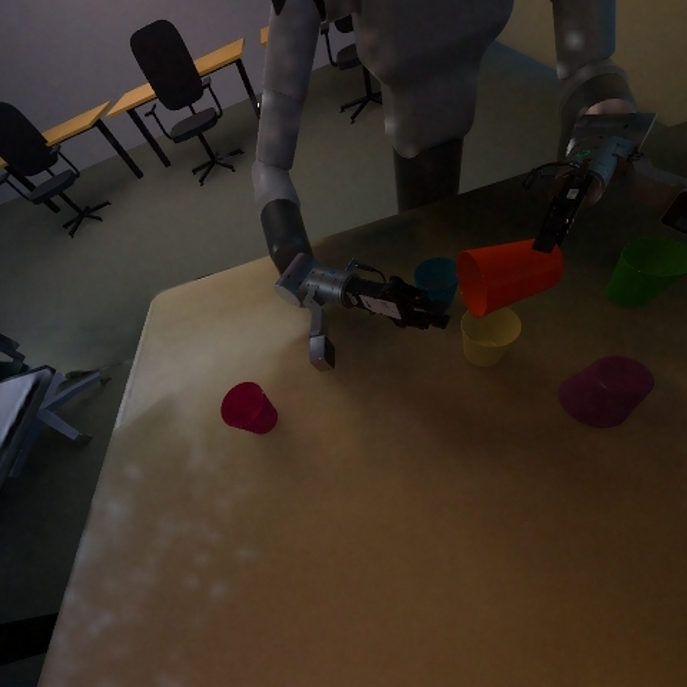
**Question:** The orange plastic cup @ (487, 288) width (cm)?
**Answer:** 6.3

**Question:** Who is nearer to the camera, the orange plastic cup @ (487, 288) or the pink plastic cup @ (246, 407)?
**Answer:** orange plastic cup

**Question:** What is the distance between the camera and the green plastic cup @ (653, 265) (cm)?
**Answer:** 45.7

